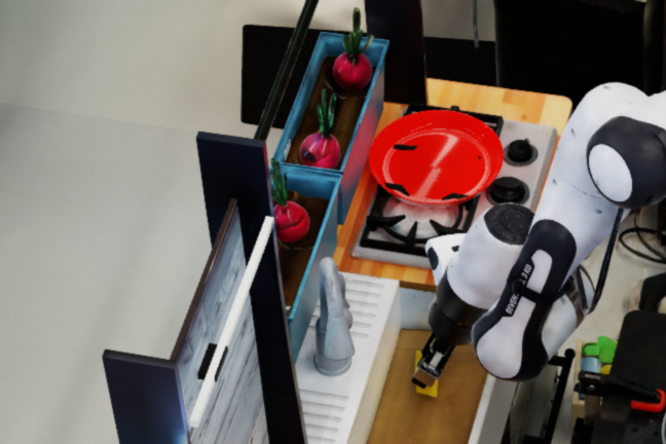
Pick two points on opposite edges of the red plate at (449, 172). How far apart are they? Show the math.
Actual span ≈ 18.3 cm
Edges: (369, 158), (503, 158)
Apparent span = 503 - 369 = 134 px
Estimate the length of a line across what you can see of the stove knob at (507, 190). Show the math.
Actual span ≈ 5.0 cm
Edges: (489, 190), (525, 190)
Apparent span = 525 - 489 = 36 px
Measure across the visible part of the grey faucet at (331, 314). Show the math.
Actual span ≈ 12.5 cm
Edges: (320, 262), (341, 360)
Apparent span = sqrt((341 - 320)^2 + (360 - 262)^2) = 100 px
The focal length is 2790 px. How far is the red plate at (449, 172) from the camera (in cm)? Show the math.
Depth = focal length * actual span / apparent span = 2790 * 18.3 / 134 = 381.0 cm
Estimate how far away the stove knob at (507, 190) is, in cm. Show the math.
Depth = focal length * actual span / apparent span = 2790 * 5.0 / 36 = 387.5 cm
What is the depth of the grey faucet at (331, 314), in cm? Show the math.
Depth = focal length * actual span / apparent span = 2790 * 12.5 / 100 = 348.8 cm
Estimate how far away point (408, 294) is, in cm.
372.7
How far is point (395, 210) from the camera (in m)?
3.774
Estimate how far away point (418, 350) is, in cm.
366.7
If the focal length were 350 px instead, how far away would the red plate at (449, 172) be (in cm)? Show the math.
Depth = focal length * actual span / apparent span = 350 * 18.3 / 134 = 47.8 cm
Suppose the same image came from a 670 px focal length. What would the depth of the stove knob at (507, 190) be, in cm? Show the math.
Depth = focal length * actual span / apparent span = 670 * 5.0 / 36 = 93.1 cm
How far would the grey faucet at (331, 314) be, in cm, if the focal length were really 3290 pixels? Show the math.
Depth = focal length * actual span / apparent span = 3290 * 12.5 / 100 = 411.2 cm
